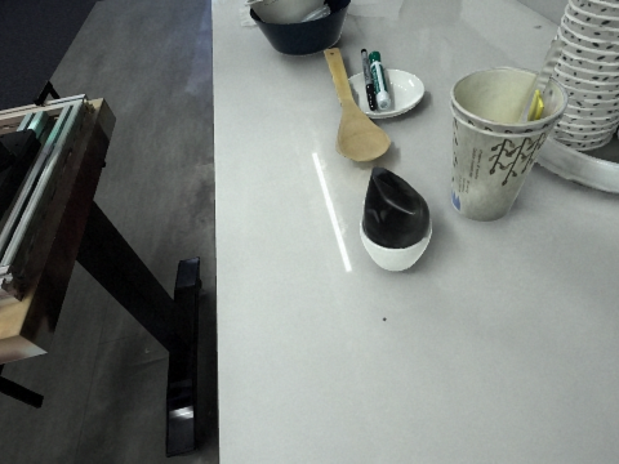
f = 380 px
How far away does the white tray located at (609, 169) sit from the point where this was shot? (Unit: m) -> 0.353 m
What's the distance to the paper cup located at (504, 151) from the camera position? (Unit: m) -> 0.296 m
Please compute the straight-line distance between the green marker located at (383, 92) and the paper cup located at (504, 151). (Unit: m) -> 0.253 m
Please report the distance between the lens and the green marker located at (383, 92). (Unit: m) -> 0.509 m
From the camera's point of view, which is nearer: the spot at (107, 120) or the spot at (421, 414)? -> the spot at (421, 414)
